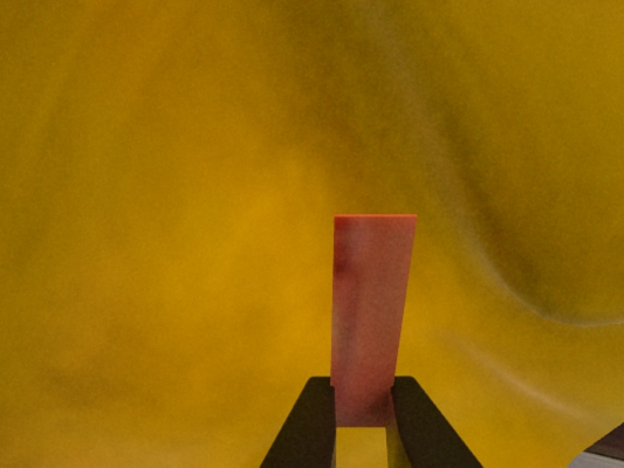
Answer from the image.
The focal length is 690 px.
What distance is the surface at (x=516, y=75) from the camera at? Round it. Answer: Approximately 9 cm.
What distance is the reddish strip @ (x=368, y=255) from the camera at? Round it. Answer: Approximately 9 cm.
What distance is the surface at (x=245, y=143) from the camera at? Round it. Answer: Approximately 14 cm.
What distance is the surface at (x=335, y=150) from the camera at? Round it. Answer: Approximately 15 cm.
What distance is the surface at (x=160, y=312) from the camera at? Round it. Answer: Approximately 13 cm.
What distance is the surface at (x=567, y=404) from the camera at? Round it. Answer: Approximately 19 cm.
